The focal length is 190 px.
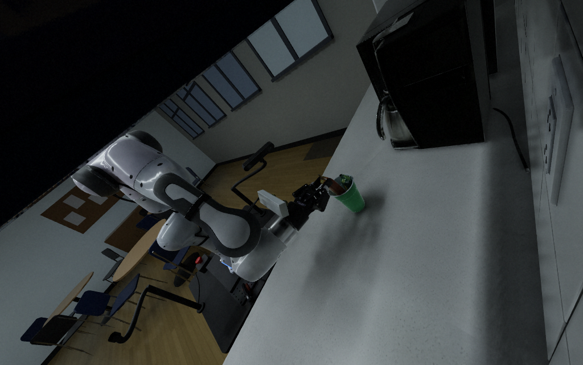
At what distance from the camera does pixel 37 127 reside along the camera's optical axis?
197 millimetres

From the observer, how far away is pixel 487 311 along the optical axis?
339mm

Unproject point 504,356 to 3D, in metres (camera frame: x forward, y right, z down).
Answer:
(0.299, 0.336, 0.274)

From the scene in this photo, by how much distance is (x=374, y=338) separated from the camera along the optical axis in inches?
16.08

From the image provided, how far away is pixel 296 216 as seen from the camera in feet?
1.670

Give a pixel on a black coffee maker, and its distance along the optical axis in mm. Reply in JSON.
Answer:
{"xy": [445, 89], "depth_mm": 491}

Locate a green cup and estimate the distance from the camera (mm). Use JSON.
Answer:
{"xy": [351, 200], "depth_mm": 603}

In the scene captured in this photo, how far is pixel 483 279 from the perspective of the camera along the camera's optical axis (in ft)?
1.203

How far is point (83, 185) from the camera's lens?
1.524 feet

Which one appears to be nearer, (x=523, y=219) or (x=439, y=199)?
(x=523, y=219)

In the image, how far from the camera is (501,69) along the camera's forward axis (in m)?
0.675

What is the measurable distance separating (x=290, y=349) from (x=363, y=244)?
340mm

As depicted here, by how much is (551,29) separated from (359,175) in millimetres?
584

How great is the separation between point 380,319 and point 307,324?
196 millimetres

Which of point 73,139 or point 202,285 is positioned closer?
point 73,139

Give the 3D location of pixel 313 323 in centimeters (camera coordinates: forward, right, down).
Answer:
(50.4, 5.8, 37.4)

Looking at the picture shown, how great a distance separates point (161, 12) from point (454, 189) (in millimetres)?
689

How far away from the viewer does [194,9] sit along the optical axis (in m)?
0.275

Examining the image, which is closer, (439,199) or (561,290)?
(561,290)
